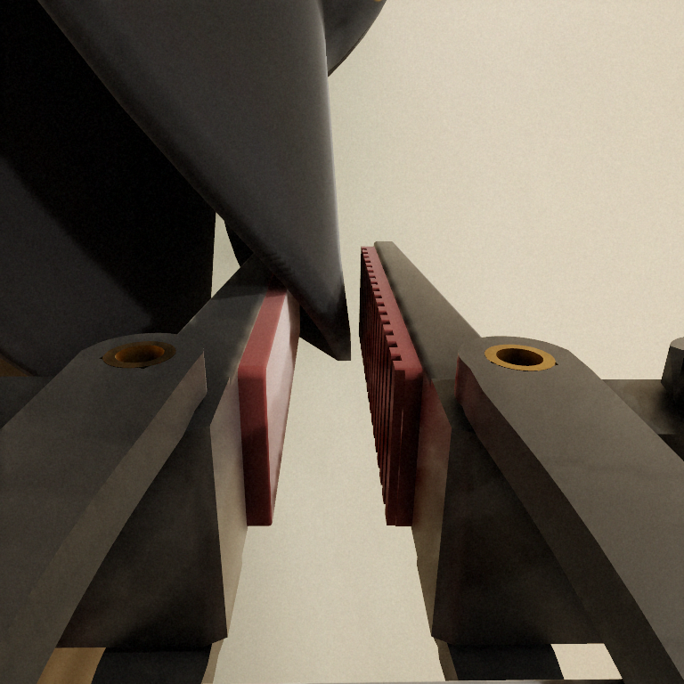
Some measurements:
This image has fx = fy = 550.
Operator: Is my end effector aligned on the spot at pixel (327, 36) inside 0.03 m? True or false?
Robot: false
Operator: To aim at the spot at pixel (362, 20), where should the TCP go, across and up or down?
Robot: 0.010 m right and 0.063 m up
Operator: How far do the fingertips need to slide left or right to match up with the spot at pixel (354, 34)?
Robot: 0.007 m right
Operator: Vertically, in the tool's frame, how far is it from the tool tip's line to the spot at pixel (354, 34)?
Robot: 0.059 m up
